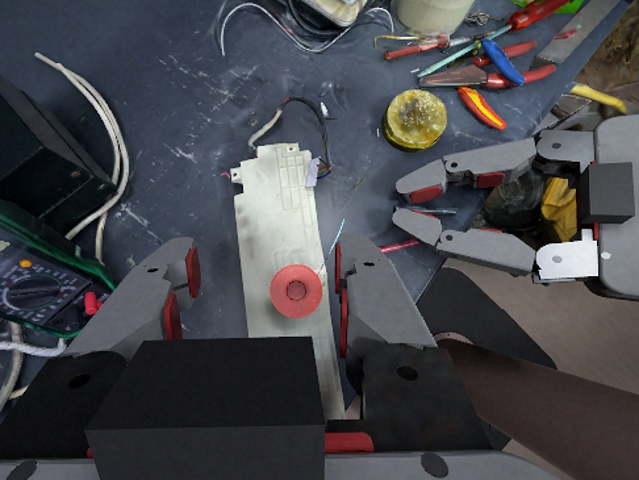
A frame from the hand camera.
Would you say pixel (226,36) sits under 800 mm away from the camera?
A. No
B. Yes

B. Yes

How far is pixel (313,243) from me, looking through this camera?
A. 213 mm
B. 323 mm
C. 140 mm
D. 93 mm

B. 323 mm

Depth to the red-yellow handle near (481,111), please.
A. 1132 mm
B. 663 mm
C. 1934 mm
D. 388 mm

D. 388 mm

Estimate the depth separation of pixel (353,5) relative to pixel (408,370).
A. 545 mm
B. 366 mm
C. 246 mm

C. 246 mm

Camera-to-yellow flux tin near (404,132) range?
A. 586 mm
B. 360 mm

B. 360 mm

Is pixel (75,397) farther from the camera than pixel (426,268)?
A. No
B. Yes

A. No

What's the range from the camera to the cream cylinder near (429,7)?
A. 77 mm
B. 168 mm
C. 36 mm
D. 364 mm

D. 364 mm

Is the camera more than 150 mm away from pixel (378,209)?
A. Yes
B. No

A. Yes

